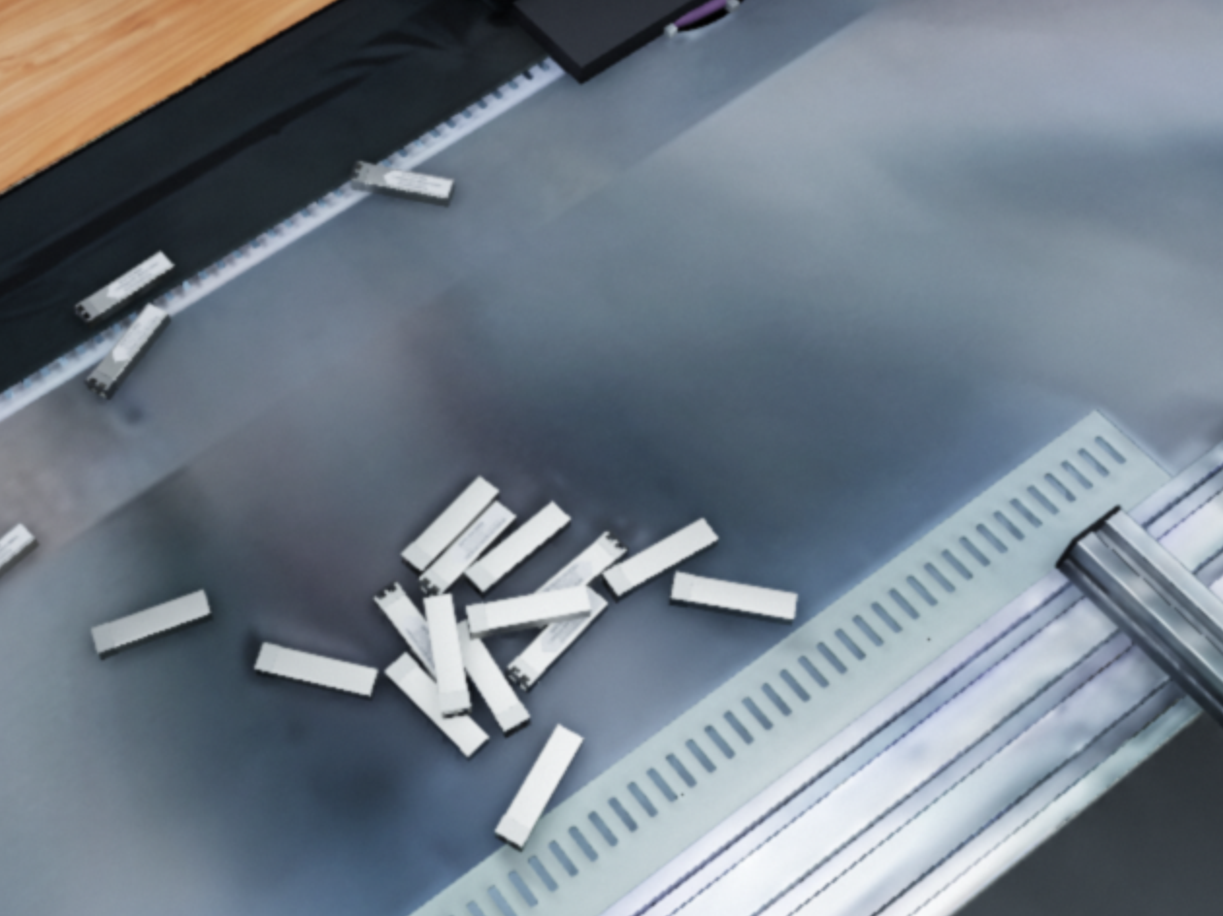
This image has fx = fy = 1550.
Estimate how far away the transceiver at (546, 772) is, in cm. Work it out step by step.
Physical span ≈ 5.8 cm
Edges: (506, 844), (570, 731)
Span in the image = sqrt((570 - 506)^2 + (844 - 731)^2) = 130 px
Depth = focal length * physical span / span in the image = 1550 * 5.8 / 130 = 69.2 cm
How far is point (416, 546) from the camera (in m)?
0.750
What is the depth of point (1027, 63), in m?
0.867
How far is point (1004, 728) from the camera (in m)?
0.705
